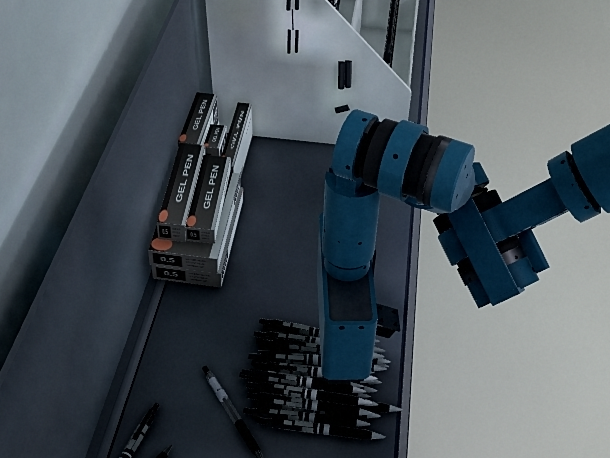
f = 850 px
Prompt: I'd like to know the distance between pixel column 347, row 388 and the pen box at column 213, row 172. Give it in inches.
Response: 13.5 inches

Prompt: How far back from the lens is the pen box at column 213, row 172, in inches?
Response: 44.0 inches

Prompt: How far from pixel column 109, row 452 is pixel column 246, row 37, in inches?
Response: 22.5 inches

